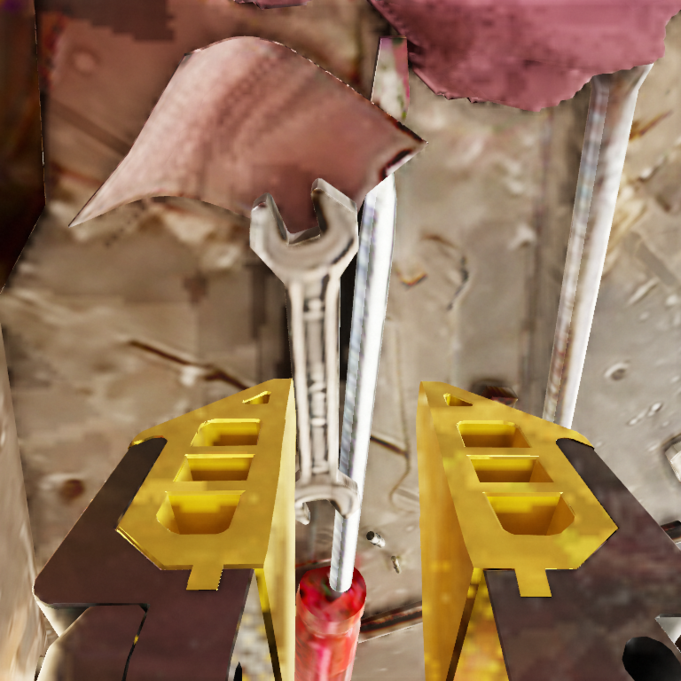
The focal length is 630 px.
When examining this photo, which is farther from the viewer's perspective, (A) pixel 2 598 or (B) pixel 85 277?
(A) pixel 2 598

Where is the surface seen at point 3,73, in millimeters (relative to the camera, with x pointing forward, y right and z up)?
(98, -53, 42)

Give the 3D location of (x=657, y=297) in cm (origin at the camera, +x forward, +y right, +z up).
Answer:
(17.3, 8.7, 1.2)

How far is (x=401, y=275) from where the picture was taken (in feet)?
0.481

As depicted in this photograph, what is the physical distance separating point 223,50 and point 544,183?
7.8 cm

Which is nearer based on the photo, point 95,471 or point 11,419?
point 11,419

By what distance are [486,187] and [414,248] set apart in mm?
20

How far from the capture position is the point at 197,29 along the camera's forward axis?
0.338 feet

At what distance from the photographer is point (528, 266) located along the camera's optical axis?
0.154 meters

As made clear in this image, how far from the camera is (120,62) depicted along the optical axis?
0.103 m

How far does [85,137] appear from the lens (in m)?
0.110

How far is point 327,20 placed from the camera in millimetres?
107

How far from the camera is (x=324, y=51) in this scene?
0.361 ft

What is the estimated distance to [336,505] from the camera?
0.584 feet

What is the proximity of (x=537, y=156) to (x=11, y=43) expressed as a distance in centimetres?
10.0

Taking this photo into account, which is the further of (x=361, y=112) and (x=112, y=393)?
(x=112, y=393)
